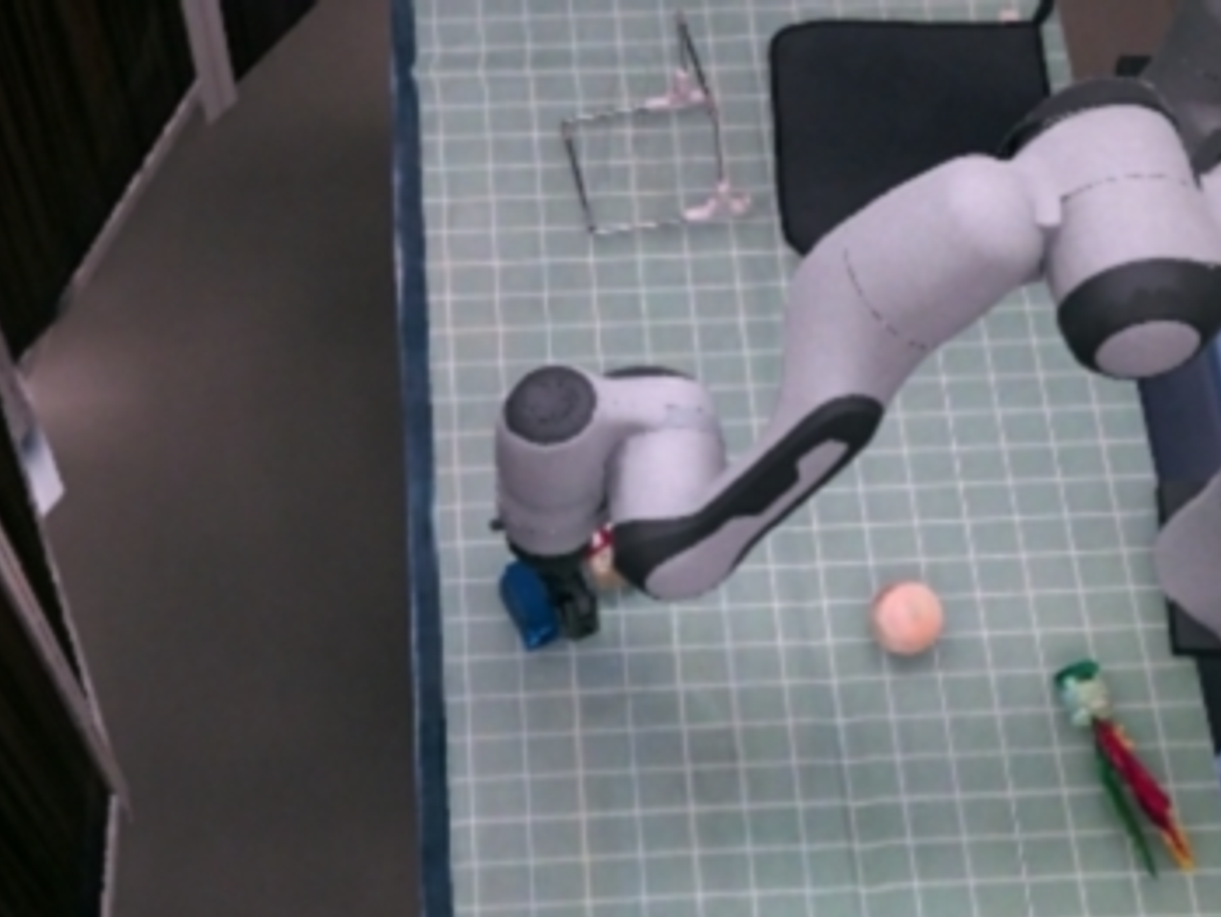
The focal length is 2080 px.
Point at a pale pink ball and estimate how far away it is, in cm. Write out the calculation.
Pixel: (901, 615)
Endpoints: (869, 617), (941, 617)
Size in the image = 941 − 869 = 72 px
Physical size ≈ 6.2 cm
Distance from the camera = focal length × physical size ÷ size in the image = 2080 × 6.2 ÷ 72 = 179.1 cm
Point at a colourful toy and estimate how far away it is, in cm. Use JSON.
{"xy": [1076, 681], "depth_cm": 184.2}
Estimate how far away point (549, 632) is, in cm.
187.0
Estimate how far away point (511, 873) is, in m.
1.797
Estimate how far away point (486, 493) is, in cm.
195.9
